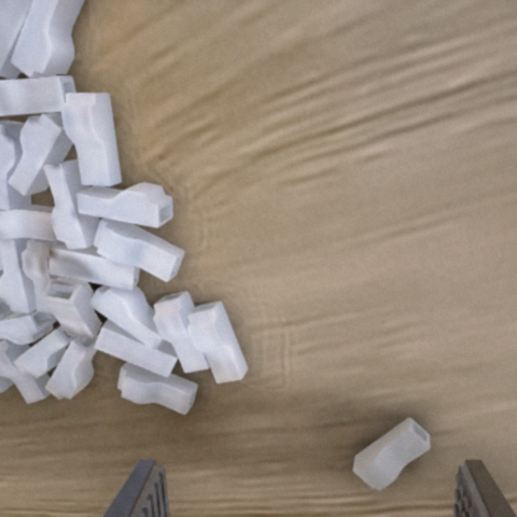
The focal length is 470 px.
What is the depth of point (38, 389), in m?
0.18
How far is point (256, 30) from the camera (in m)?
0.13
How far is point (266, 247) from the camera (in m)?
0.15
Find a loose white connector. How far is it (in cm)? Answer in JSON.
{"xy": [53, 91], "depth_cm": 13.7}
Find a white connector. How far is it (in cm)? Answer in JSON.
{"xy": [405, 449], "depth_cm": 15.5}
